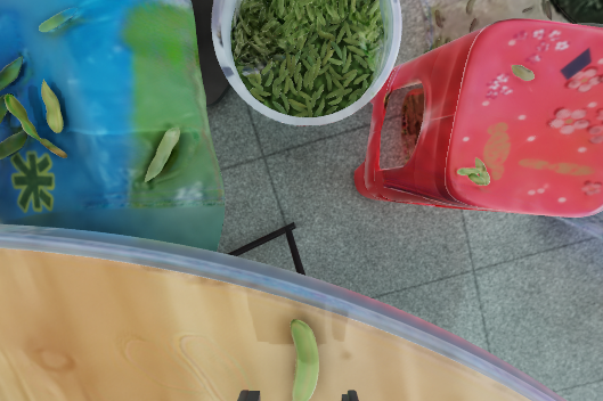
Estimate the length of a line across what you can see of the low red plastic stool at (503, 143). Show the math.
Actual span ≈ 27.9 cm
Opposite edges: (496, 211), (517, 18)
Span in the image = √((517 - 496)² + (211 - 18)²) = 194 px
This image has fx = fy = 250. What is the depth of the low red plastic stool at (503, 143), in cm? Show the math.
Depth = focal length × actual span / span in the image = 250 × 27.9 / 194 = 36.0 cm
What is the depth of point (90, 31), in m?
0.179
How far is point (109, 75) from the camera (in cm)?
18.9
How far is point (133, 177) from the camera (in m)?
0.213
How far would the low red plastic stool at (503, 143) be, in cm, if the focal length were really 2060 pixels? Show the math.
Depth = focal length × actual span / span in the image = 2060 × 27.9 / 194 = 296.3 cm
